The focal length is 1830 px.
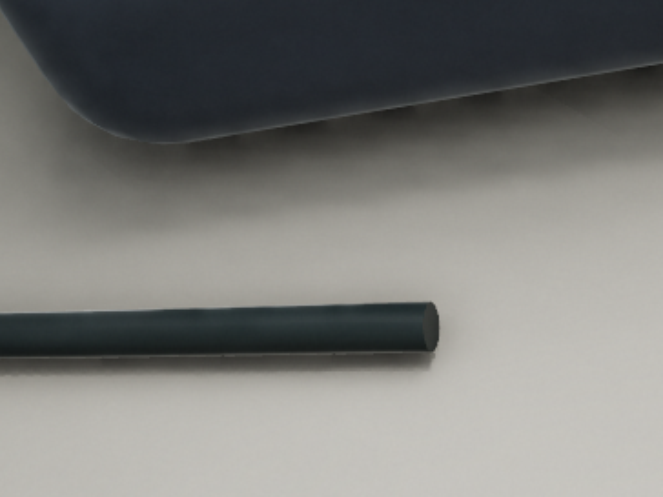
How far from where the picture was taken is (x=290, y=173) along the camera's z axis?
402mm

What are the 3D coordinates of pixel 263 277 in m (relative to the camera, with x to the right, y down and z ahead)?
(-0.014, 0.006, 0.386)

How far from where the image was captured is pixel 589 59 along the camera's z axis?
1.190 ft

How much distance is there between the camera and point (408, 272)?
1.225 feet

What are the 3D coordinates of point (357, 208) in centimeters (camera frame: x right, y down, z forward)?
(0.6, -0.8, 38.9)

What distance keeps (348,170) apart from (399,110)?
0.061 feet

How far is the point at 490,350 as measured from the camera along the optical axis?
35.5cm

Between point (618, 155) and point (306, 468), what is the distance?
9.1cm

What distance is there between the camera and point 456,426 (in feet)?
1.14

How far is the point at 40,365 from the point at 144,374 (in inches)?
1.02

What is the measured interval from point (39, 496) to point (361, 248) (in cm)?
8.3

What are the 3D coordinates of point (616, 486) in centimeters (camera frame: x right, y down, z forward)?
(5.1, 4.3, 32.7)

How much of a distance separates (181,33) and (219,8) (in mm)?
11

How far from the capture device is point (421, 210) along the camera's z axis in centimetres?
38.3

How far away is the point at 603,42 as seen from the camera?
1.173ft

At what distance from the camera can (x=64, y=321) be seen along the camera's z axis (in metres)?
0.38

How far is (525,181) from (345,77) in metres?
0.04

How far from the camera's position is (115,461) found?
1.210 ft
